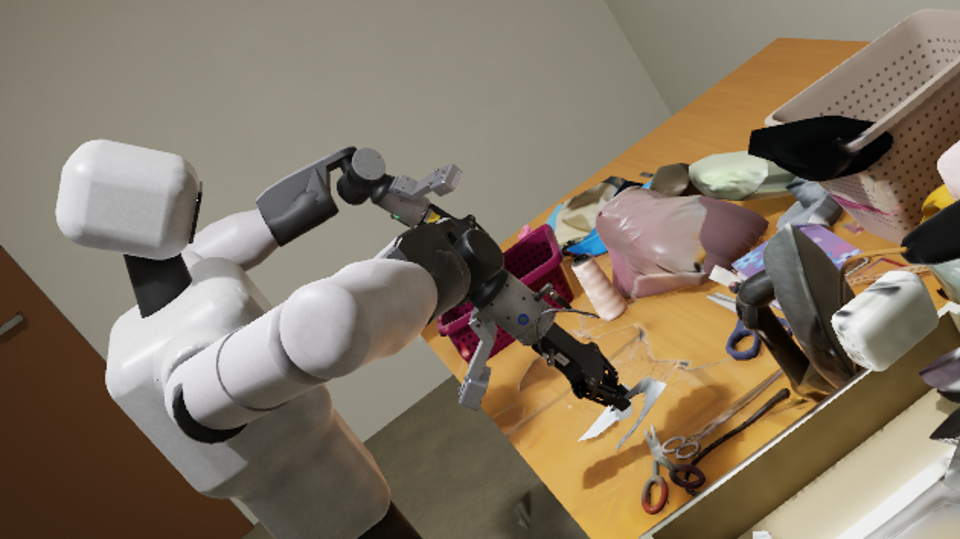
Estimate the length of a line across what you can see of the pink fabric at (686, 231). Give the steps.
Real size ≈ 25.4 cm
Opposite edges: (606, 248), (761, 216)
Size in the image = √((761 − 606)² + (248 − 216)²) = 158 px
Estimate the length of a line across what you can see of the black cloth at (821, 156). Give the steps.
Real size ≈ 8.6 cm
Opposite edges: (815, 117), (826, 180)
Size in the image = √((826 − 815)² + (180 − 117)²) = 64 px
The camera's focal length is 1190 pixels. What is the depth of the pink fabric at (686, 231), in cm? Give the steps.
Depth = focal length × real size ÷ size in the image = 1190 × 25.4 ÷ 158 = 191.3 cm
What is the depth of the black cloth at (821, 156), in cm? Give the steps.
Depth = focal length × real size ÷ size in the image = 1190 × 8.6 ÷ 64 = 159.9 cm
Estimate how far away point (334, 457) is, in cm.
150.0
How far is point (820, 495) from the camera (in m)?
1.282
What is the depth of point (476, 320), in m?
1.400
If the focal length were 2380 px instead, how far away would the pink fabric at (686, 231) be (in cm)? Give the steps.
Depth = focal length × real size ÷ size in the image = 2380 × 25.4 ÷ 158 = 382.6 cm
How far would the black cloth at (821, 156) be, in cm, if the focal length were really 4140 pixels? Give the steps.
Depth = focal length × real size ÷ size in the image = 4140 × 8.6 ÷ 64 = 556.3 cm
